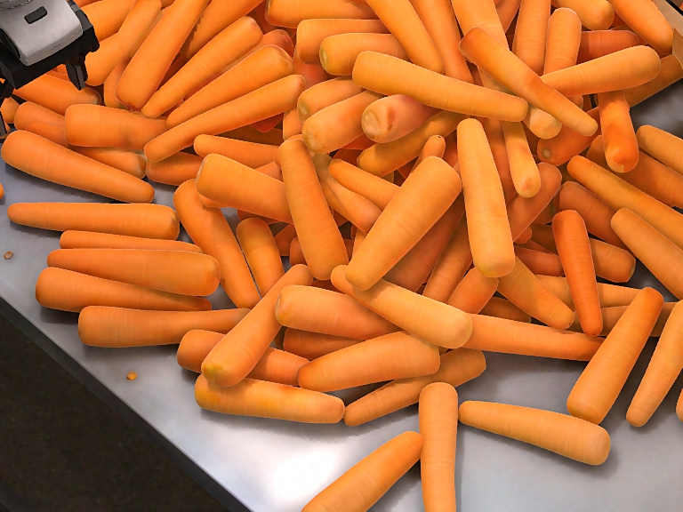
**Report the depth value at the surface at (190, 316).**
2.68 m

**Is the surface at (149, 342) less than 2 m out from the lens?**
no

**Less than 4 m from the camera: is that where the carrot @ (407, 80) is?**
yes

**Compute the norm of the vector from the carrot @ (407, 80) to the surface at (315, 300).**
0.26 m

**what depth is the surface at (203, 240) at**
2.73 m

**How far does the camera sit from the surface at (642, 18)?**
2.77 m

